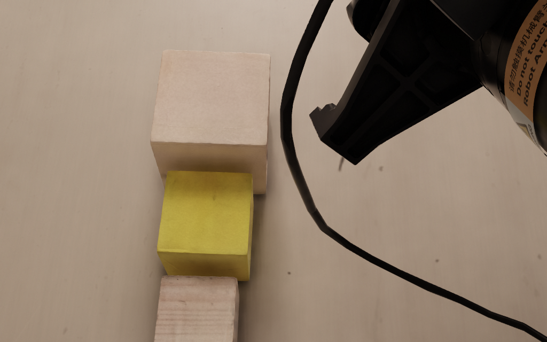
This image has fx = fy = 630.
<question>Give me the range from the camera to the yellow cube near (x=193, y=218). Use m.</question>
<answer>approx. 0.426 m</answer>
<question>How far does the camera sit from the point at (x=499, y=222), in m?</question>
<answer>approx. 0.492 m</answer>
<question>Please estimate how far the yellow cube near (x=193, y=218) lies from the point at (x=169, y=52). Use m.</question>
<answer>approx. 0.127 m</answer>
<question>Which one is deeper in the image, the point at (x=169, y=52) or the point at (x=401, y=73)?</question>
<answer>the point at (x=169, y=52)</answer>
